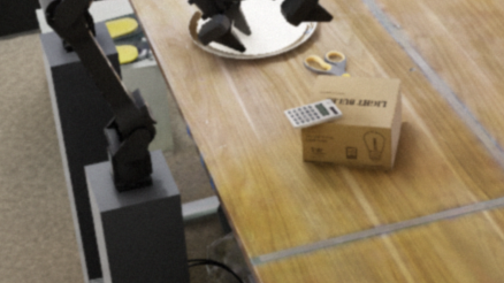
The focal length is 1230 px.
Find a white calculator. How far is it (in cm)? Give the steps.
Pixel: (307, 114)
Edge pixels: (288, 120), (336, 107)
Span in the image = sqrt((336 - 288)^2 + (120 - 107)^2) = 50 px
Actual span: about 8.7 cm
Distance from the camera = focal length * actual span / span in the image = 1230 * 8.7 / 50 = 214.0 cm
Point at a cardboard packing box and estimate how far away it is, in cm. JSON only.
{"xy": [378, 99], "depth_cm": 212.1}
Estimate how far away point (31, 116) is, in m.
3.910
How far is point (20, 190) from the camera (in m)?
3.602
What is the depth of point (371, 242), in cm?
195.8
